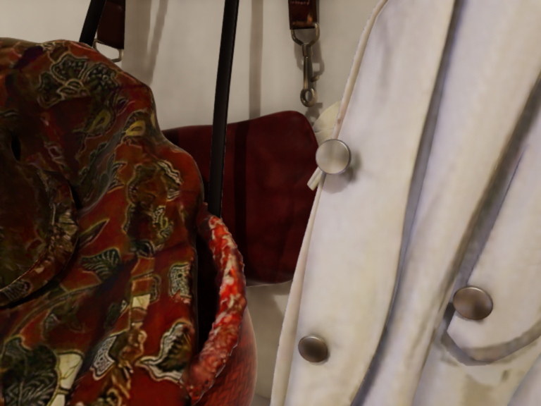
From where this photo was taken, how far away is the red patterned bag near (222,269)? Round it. around 28 centimeters
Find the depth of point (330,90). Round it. around 38 centimeters
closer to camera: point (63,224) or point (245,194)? point (63,224)
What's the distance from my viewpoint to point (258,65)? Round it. around 40 centimeters
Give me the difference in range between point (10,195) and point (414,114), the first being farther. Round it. around 10 centimeters
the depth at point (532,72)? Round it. around 18 centimeters
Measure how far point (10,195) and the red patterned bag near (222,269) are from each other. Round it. around 15 centimeters
